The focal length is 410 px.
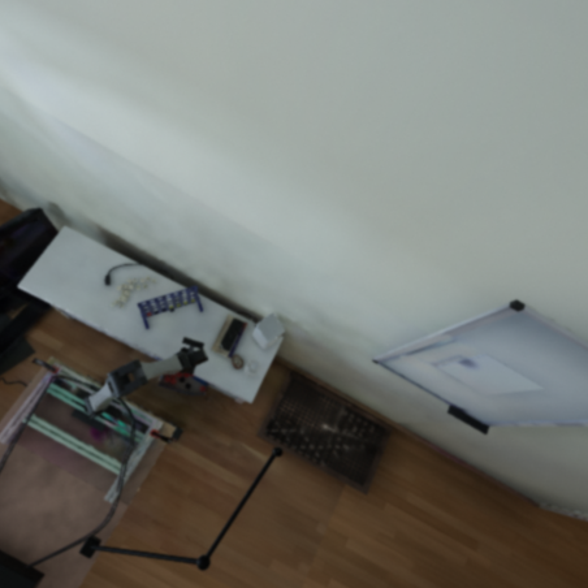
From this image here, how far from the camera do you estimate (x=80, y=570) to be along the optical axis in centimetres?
153.7

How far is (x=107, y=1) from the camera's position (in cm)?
80.6

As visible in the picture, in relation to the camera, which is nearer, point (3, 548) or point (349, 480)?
point (3, 548)

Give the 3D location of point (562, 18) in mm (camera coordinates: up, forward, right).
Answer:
(326, 490, 318)

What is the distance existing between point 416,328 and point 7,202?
2.650 meters

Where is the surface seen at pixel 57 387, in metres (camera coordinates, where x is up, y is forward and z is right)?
(-0.381, 1.677, -0.967)

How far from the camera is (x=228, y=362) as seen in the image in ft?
6.516

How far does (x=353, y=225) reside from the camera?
3.428ft

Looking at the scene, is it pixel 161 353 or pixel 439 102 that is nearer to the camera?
pixel 439 102

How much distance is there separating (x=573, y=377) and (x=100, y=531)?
1740 millimetres

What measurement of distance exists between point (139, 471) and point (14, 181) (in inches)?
63.52

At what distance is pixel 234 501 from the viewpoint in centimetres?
236.4

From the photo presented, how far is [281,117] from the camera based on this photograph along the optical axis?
84.5cm

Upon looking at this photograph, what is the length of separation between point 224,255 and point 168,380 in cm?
102.7

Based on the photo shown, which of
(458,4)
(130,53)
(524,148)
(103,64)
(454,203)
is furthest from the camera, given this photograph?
(103,64)

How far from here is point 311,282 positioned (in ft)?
4.784

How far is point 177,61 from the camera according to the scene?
852 millimetres

